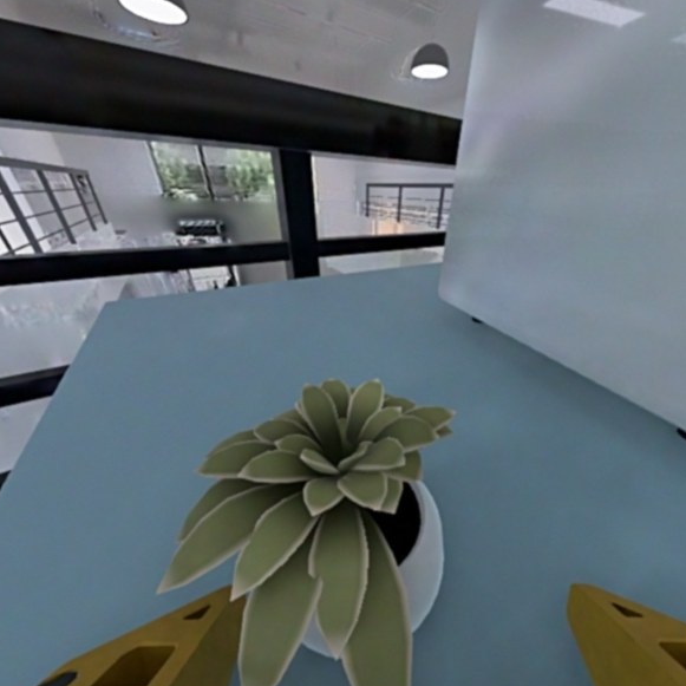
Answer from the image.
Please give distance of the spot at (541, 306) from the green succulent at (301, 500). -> Around 21.3 centimeters
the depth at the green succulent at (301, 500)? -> Around 7.1 centimeters
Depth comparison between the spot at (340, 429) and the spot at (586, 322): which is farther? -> The spot at (586, 322)
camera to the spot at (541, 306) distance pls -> Around 19.3 centimeters
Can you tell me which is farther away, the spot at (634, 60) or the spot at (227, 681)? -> The spot at (634, 60)
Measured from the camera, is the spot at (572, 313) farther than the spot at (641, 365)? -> Yes
